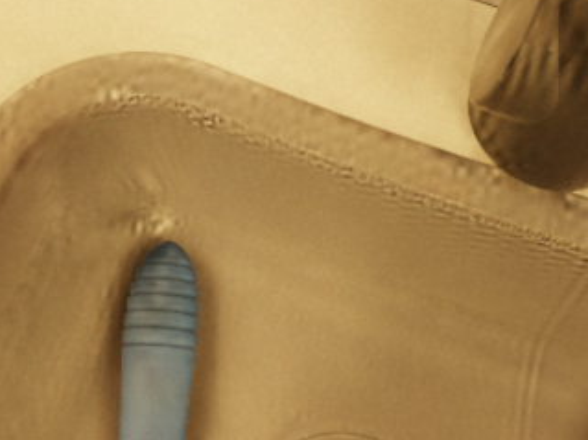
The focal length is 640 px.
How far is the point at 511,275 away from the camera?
173mm

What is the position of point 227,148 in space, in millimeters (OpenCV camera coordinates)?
(-17, -18, 157)

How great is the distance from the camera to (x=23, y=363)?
189 millimetres

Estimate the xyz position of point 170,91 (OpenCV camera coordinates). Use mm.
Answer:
(-29, -30, 145)

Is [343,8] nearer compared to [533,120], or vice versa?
[533,120]

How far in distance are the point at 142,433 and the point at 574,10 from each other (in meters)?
0.145

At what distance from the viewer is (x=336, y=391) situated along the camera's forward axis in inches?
8.09

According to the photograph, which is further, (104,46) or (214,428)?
(214,428)

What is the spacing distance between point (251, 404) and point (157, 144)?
0.284 feet

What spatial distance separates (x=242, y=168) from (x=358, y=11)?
5.0cm

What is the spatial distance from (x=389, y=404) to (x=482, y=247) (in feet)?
0.225

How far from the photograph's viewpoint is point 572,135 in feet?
0.426

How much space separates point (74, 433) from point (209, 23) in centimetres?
12.7

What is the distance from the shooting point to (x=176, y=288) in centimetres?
19.2

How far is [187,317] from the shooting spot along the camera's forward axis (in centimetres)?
18.9

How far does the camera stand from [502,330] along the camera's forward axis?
0.208 metres

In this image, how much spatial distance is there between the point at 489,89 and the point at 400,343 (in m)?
0.105

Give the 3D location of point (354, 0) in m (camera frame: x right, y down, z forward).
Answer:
(0.015, -0.057, 0.165)

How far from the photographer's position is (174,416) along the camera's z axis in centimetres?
18.0

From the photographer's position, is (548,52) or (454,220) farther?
(454,220)

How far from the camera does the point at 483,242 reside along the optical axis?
0.160 metres

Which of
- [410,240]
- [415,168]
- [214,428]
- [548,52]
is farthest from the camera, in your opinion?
[214,428]

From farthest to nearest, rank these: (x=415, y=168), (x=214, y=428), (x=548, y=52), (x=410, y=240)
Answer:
(x=214, y=428) → (x=410, y=240) → (x=415, y=168) → (x=548, y=52)
